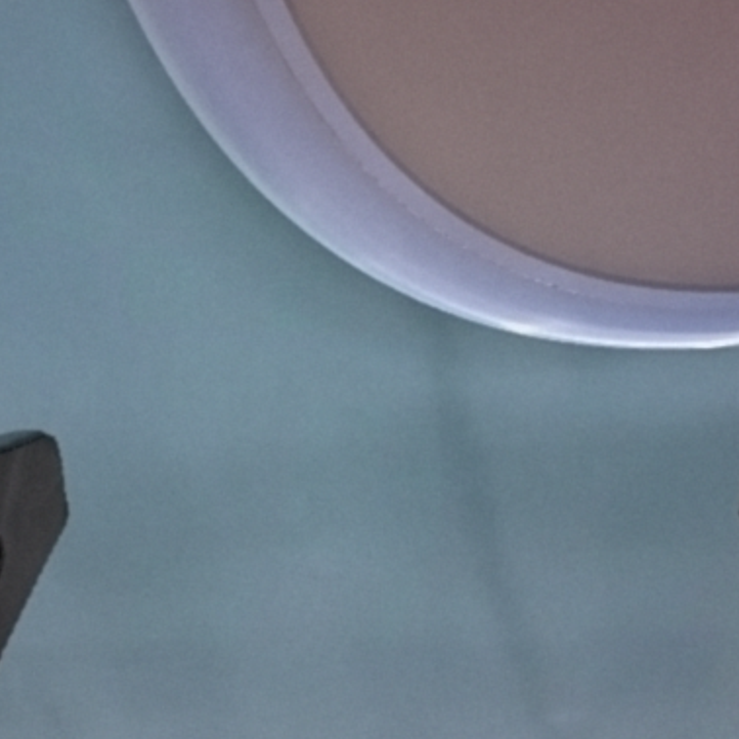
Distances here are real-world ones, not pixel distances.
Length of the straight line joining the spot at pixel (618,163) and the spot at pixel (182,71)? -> about 0.082 m
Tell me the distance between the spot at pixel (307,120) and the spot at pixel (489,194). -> about 0.036 m
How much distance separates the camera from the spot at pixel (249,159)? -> about 0.099 m
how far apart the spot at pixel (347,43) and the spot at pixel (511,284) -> about 0.057 m
